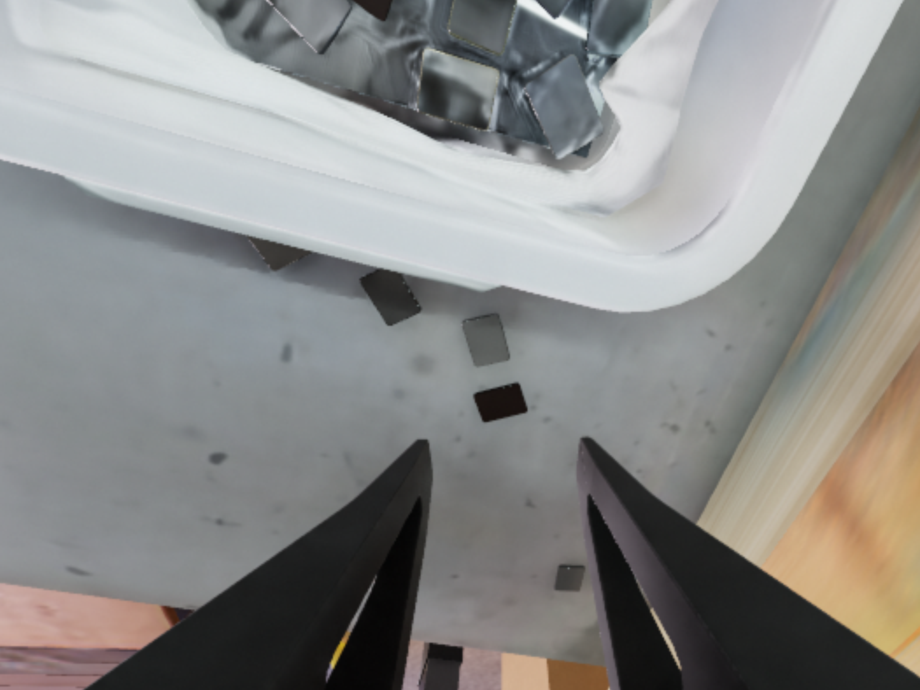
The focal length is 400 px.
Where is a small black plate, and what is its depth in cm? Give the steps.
Pixel: (507, 396)
Endpoints: (478, 408), (523, 396)
Size in pixels = √((523 - 478)² + (408 - 396)²) = 47 px
True size ≈ 1.8 cm
Distance from the camera = focal length × true size / size in pixels = 400 × 1.8 / 47 = 15.3 cm
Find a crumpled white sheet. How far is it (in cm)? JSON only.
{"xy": [100, 9], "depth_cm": 8.6}
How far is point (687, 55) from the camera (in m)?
0.083
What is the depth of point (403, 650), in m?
0.085
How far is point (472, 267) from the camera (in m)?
0.071
